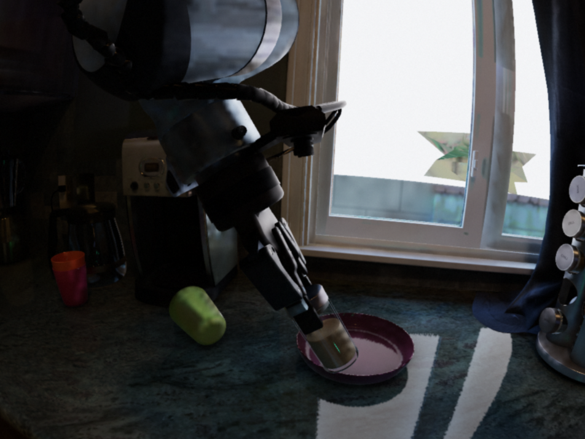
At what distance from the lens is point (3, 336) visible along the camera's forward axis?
430mm

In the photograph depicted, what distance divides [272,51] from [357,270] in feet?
2.033

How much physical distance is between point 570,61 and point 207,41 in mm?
747

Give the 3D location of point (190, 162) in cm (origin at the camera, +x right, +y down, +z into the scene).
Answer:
(-8.7, -4.9, 27.2)

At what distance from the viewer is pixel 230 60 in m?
0.212

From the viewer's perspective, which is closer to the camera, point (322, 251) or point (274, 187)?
point (274, 187)

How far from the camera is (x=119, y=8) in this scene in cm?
13.3

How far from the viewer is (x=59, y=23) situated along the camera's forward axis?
72.8 centimetres

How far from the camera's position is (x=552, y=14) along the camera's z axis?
490 mm

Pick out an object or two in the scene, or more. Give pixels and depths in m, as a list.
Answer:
- green plastic cup (184,304): 0.504 m
- silver spice rack (570,353): 0.380 m

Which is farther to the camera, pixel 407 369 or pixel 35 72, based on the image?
pixel 35 72

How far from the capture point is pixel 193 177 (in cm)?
29.8

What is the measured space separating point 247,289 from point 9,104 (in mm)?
978

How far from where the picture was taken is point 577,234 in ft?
1.217

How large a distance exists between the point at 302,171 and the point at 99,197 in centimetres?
64.3

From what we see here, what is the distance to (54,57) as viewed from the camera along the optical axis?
749mm

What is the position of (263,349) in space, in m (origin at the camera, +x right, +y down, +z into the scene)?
(-0.047, 0.204, 0.494)
